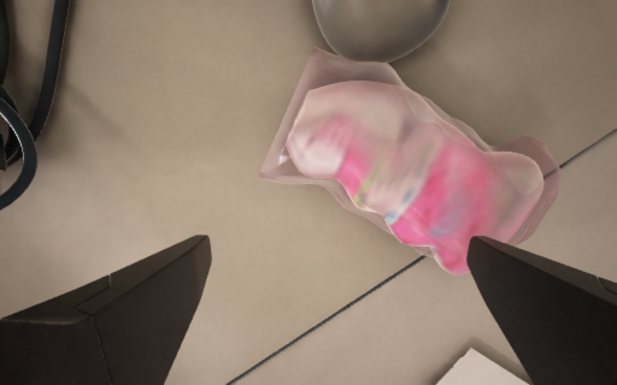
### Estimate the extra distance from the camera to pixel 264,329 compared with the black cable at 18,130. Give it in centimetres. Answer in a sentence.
The difference in camera distance, pixel 264,329 minus the black cable at 18,130, is 6.5 centimetres.

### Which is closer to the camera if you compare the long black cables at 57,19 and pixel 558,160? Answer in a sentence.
Of pixel 558,160 and the long black cables at 57,19, the one nearer the lens is the long black cables at 57,19.

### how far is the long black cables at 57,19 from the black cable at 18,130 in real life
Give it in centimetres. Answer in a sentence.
The Euclidean distance from the black cable at 18,130 to the long black cables at 57,19 measures 5.6 centimetres.

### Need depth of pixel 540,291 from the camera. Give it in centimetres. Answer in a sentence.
The estimated depth of pixel 540,291 from the camera is 7.8 centimetres.

